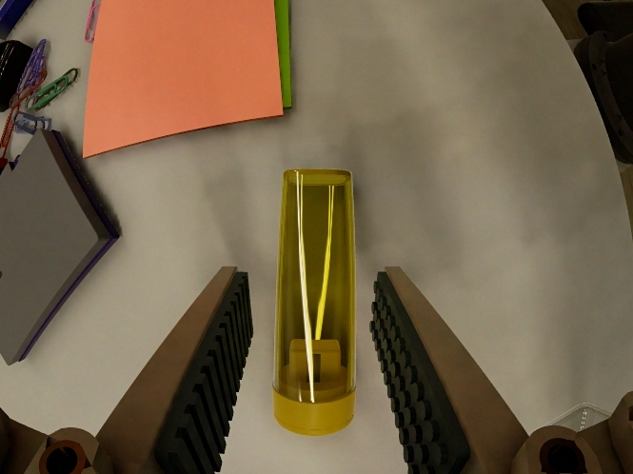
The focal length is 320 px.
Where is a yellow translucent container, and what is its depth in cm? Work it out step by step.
Position in the image: (326, 257)
Endpoints: (314, 168), (314, 402)
Size in pixels = 402 − 168 = 234 px
Real size ≈ 6.3 cm
Distance from the camera = focal length × real size / size in pixels = 320 × 6.3 / 234 = 8.6 cm
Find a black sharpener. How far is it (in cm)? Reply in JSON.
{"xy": [1, 88], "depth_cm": 8.3}
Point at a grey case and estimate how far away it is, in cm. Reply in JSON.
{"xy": [20, 299], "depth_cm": 9.2}
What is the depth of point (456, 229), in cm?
10.1
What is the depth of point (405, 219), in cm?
10.1
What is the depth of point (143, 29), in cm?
8.7
